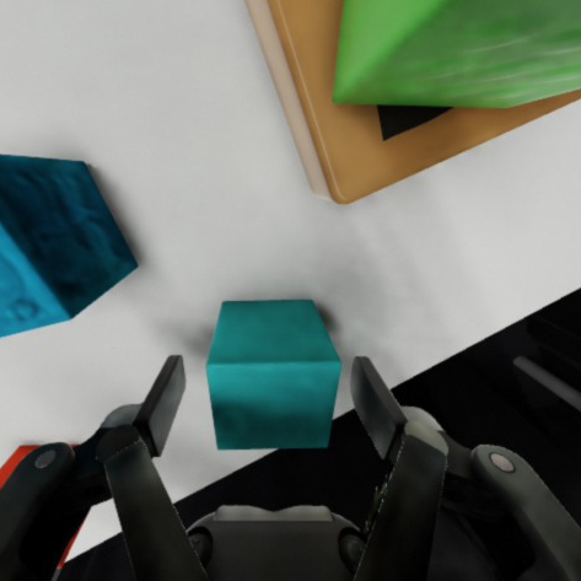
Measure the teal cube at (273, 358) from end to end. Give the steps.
Physical size ≈ 7.3 cm
Endpoints: (273, 300), (273, 448)
Size in pixels = 448 - 300 = 148 px
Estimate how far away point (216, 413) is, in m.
0.105
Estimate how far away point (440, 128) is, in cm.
7.6
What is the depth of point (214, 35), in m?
0.094
